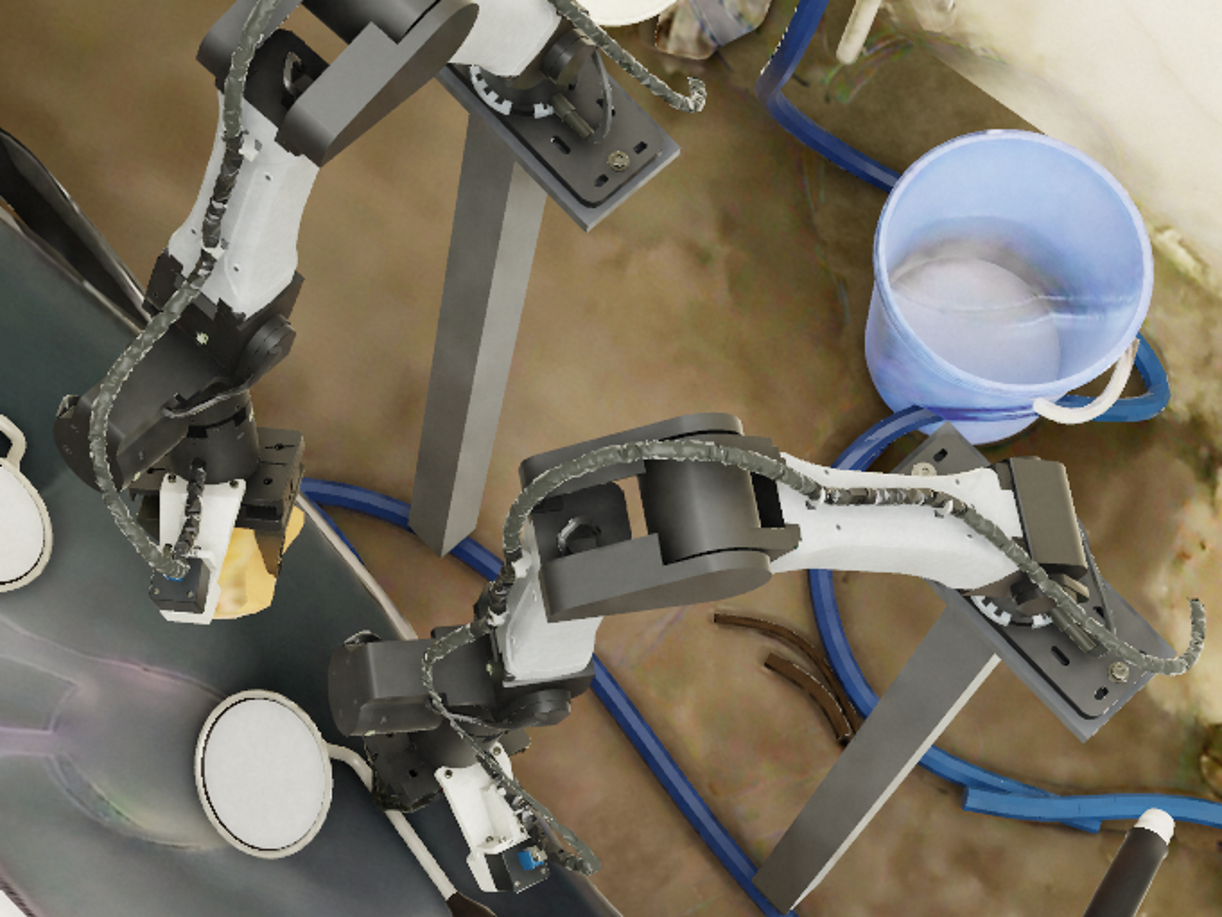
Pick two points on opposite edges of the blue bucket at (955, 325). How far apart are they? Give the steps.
True size ≈ 29.8 cm
Edge pixels: (996, 441), (1025, 131)
Apparent size = √((1025 - 996)² + (441 - 131)²) = 311 px
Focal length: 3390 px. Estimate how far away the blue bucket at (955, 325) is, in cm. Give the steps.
Depth = focal length · true size / apparent size = 3390 · 29.8 / 311 = 324.8 cm
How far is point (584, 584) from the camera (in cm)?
184.6
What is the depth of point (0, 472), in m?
2.212
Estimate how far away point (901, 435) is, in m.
3.190
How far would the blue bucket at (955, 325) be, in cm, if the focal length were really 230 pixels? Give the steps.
Depth = focal length · true size / apparent size = 230 · 29.8 / 311 = 22.0 cm
